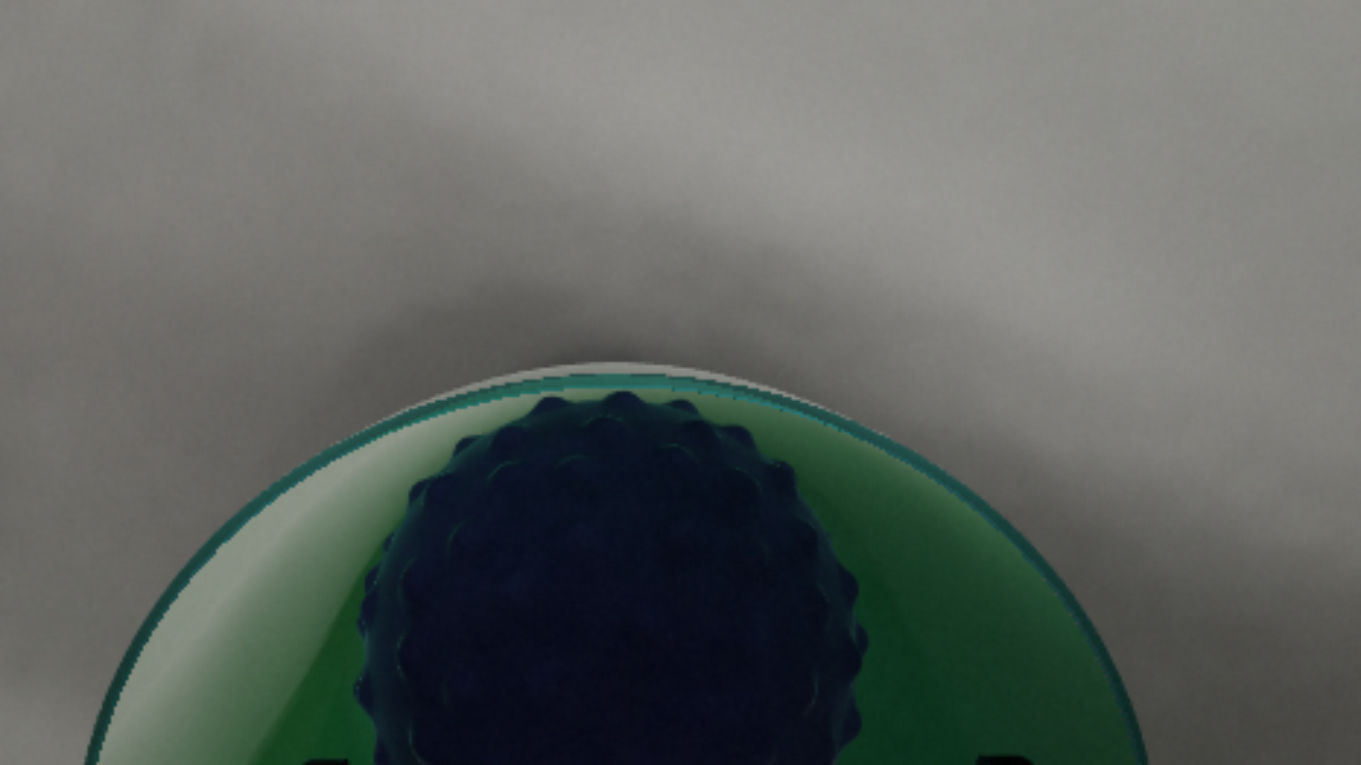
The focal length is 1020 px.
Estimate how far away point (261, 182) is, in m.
0.21
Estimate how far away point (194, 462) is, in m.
0.22
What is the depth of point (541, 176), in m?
0.21
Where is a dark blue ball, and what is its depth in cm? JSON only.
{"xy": [500, 611], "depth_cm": 14.0}
